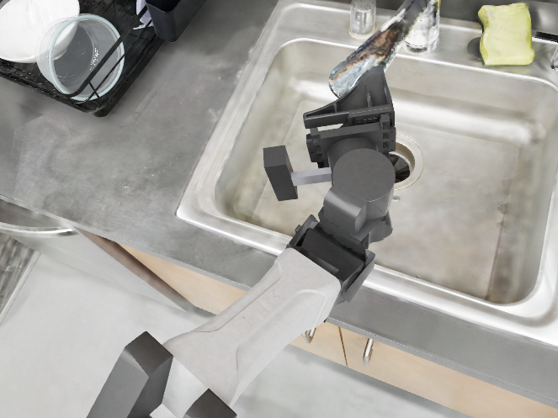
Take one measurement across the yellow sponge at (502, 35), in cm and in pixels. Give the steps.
Real size ≈ 7.5 cm
Endpoints: (480, 37), (530, 33)
Size in pixels = sqrt((530 - 480)^2 + (37 - 33)^2) = 50 px
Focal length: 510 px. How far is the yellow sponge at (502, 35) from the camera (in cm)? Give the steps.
Distance = focal length * real size / size in pixels = 510 * 7.5 / 50 = 76.5 cm
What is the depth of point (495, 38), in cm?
80.1
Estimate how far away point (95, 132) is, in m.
0.923
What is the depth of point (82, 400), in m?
1.545
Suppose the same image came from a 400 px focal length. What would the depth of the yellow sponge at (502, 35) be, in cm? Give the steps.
Distance = focal length * real size / size in pixels = 400 * 7.5 / 50 = 60.0 cm
